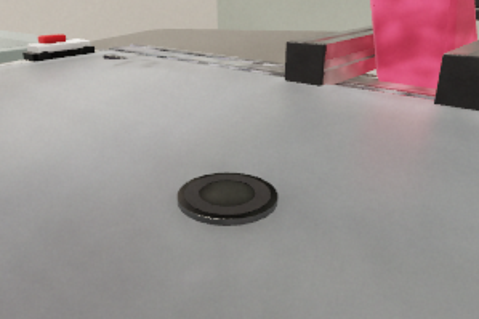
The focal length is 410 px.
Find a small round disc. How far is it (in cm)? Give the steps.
Position in the image: (258, 199)
Edges: (177, 199), (276, 199)
Size in pixels = 276 − 177 = 99 px
Physical size ≈ 3.2 cm
Depth = focal length × physical size / size in pixels = 410 × 3.2 / 99 = 13.3 cm
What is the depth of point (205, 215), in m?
0.126
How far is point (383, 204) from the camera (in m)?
0.133
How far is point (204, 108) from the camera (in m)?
0.243
